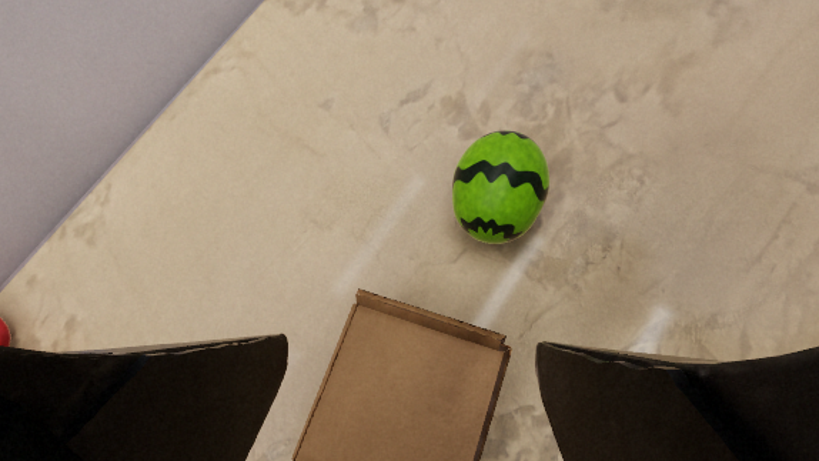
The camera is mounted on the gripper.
Operator: distance camera the green striped watermelon
Use metres. Roughly is fine.
Robot: Roughly 0.23 metres from the viewpoint.
Operator: Please tell me the depth of the brown cardboard box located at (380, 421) as seen from the camera. Use metres. Roughly is fine.
Robot: The camera is 0.20 metres from the brown cardboard box.
Operator: distance left right from fingers to the green striped watermelon? Use metres. Roughly is fine.
Robot: Maybe 0.04 metres right.
